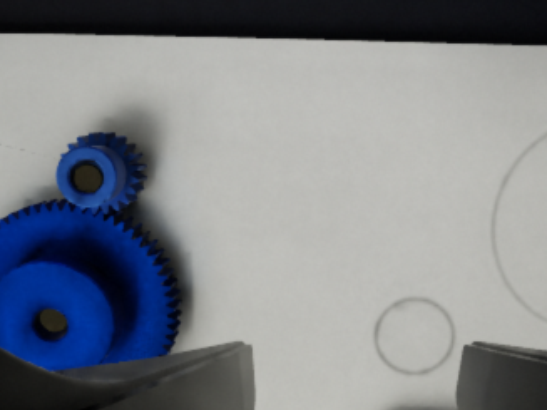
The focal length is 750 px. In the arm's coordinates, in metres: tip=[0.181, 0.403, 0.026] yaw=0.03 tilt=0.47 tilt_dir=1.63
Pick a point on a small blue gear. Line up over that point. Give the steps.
Small blue gear: pixel (121, 179)
Spot straight below the gripper: (343, 244)
Gap right in the image: about -0.059 m
Gap up in the image: about 0.021 m
Image right, in the arm's axes = (cos(yaw), sin(yaw)) = (cos(0.03), sin(0.03)) = (1.000, 0.030)
Image up, in the arm's axes = (-sin(yaw), cos(yaw)) = (-0.030, 1.000)
Move = gap right * image right + gap up * image up = -0.059 * (1.000, 0.030) + 0.021 * (-0.030, 1.000) = (-0.060, 0.019) m
Target = tip + move = (0.181, 0.403) + (-0.060, 0.019) = (0.121, 0.422) m
Distance to move = sqrt((-0.060)^2 + 0.019^2) = 0.063 m
Already lined up (within 0.02 m)? 0.063 >= 0.02, so no
